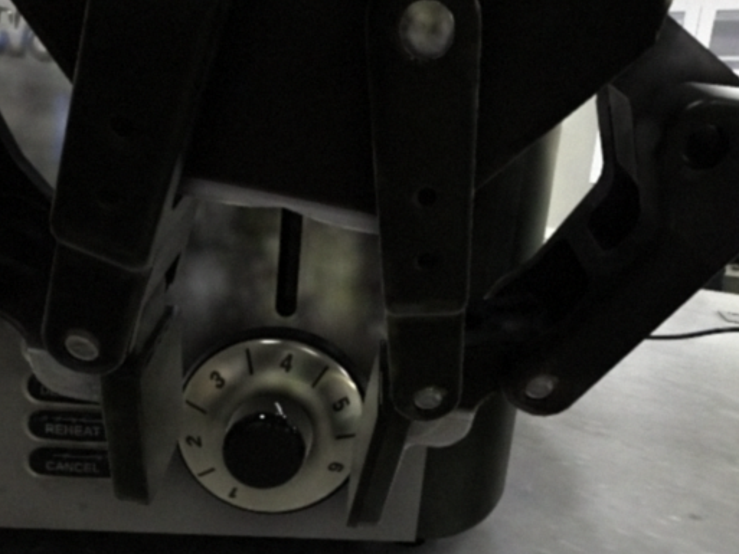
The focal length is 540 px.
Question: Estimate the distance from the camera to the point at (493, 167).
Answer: Looks like 2.8 inches.

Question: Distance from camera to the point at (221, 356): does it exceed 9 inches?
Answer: No

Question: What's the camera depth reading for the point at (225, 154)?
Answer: 2.8 inches, roughly.

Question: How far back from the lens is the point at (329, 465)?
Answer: It's about 5.4 inches away.

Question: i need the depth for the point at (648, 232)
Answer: 2.9 inches or so.

